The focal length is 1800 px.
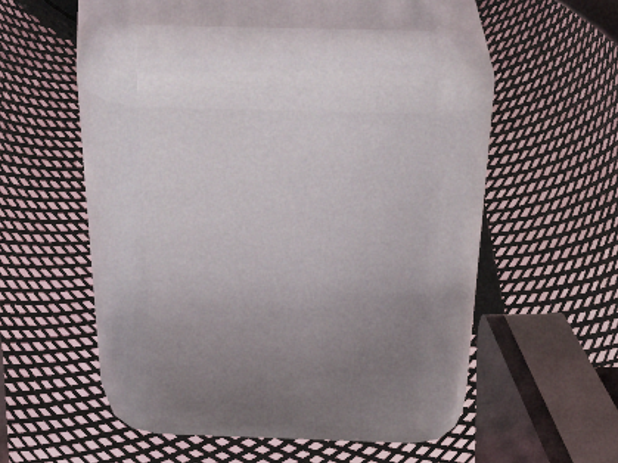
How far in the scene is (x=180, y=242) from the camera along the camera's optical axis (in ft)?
0.527

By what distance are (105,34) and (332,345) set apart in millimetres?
37

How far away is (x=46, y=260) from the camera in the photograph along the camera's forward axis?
0.282 m

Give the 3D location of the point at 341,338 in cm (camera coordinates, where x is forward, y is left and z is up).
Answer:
(16.7, -0.3, -1.0)

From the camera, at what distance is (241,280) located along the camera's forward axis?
16.3cm

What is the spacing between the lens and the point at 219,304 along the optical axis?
0.542ft

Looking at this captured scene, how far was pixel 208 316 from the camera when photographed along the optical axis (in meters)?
0.166

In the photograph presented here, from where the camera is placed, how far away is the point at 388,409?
17.3 cm

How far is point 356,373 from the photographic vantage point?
0.558ft

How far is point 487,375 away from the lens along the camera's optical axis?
153mm

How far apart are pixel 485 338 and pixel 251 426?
0.104 feet

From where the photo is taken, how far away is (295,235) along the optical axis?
0.524 feet

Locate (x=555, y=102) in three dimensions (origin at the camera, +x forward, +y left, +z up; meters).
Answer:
(0.214, -0.029, 0.015)

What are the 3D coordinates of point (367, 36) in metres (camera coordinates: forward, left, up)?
(0.151, -0.005, 0.016)
